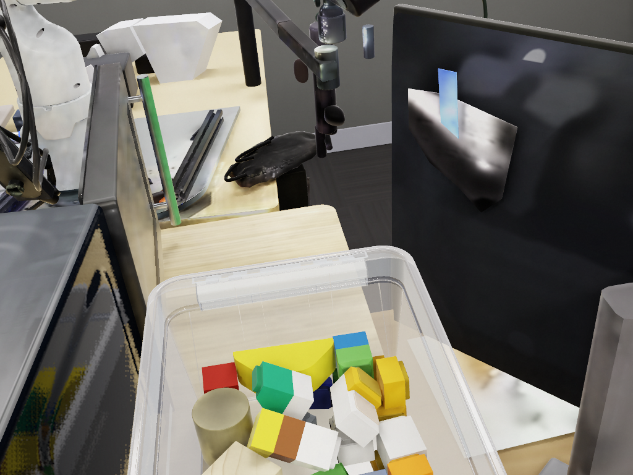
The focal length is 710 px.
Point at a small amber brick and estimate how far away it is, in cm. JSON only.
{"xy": [387, 383], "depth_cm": 62.4}
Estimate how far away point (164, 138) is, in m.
1.34
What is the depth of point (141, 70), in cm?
165.7
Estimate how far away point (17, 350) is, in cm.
41.6
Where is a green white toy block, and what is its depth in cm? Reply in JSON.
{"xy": [284, 393], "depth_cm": 61.0}
